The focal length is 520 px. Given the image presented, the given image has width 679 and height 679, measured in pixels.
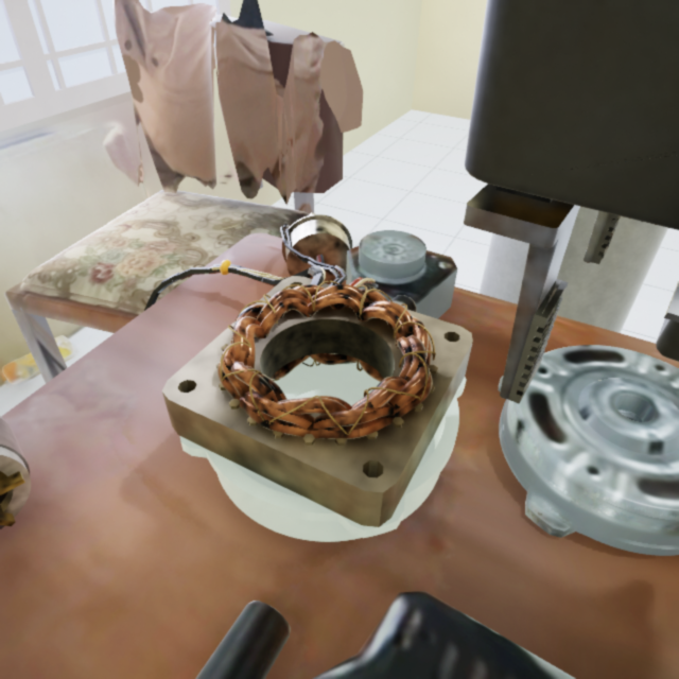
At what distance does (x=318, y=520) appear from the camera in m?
0.183

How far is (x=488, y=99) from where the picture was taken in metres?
0.128

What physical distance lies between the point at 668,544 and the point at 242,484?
167mm

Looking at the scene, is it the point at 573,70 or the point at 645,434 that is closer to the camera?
the point at 573,70

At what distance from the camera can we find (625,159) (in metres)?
0.118

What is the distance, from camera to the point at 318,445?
0.585ft

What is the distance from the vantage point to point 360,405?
0.180 metres

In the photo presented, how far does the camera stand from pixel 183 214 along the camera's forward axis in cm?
96.8

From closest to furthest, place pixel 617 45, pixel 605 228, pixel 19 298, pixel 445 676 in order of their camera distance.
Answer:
pixel 617 45 < pixel 445 676 < pixel 605 228 < pixel 19 298

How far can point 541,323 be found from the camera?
163mm

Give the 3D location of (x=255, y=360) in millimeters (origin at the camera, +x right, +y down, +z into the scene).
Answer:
(-33, 8, 205)

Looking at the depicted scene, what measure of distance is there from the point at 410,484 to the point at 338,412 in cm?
4.0

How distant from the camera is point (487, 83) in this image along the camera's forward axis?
12.6cm

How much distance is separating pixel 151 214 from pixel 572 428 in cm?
90.5

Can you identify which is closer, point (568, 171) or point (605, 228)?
point (568, 171)

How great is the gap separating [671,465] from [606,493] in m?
0.034

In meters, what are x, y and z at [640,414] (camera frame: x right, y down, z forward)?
(0.136, 0.034, 0.237)
